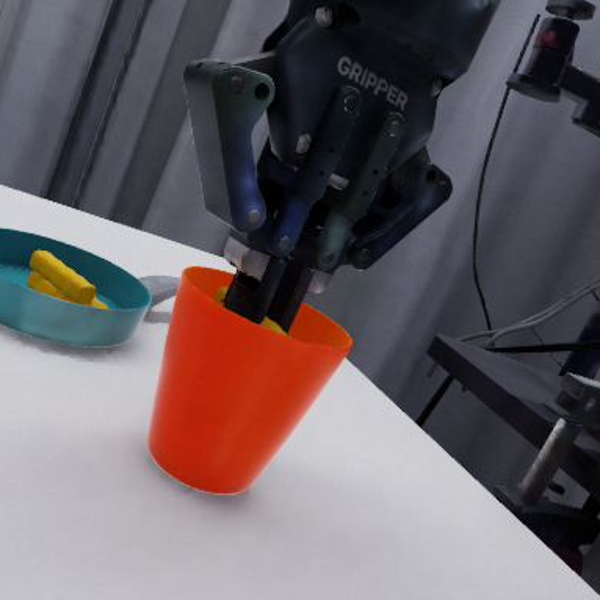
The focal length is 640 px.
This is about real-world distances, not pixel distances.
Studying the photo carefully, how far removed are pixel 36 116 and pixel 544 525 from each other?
3.273 feet

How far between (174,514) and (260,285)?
9.5 cm

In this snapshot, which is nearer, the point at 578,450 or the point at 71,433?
the point at 71,433

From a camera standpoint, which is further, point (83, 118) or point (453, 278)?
point (453, 278)

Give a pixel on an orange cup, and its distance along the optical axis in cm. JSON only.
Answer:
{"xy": [223, 434], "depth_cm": 25.3}

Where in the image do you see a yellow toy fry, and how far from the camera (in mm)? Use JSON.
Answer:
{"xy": [39, 265], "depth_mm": 383}

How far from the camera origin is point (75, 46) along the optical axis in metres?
1.07

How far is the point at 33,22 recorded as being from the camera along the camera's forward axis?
1.03 m

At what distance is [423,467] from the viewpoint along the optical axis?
0.41 meters

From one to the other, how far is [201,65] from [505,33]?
54.18 inches

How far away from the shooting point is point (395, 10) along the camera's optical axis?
0.21 metres

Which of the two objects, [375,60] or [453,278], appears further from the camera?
[453,278]

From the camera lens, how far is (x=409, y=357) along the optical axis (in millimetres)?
1682

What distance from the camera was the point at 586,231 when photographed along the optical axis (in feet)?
5.86

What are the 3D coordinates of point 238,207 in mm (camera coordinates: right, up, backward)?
(-22, 33, -232)

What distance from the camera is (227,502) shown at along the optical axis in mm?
270

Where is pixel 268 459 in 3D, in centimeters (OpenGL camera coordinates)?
(-1.4, -6.8, -27.3)

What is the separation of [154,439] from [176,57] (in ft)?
3.43

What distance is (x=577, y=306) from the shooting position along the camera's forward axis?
6.043 feet
